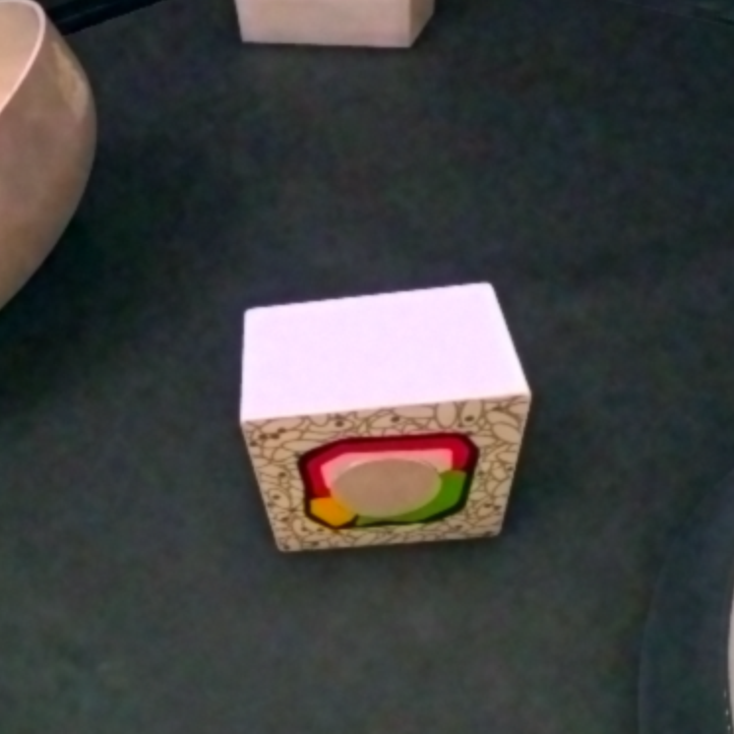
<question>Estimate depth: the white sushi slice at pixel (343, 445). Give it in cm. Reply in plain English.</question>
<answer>I'd estimate 8.6 centimetres.</answer>
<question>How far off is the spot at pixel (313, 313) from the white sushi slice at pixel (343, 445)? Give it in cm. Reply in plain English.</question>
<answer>Somewhere around 2.0 centimetres.</answer>
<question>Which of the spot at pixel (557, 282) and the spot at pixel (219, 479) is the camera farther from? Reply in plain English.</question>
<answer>It would be the spot at pixel (557, 282).</answer>
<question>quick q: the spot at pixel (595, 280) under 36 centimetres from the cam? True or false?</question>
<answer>True</answer>
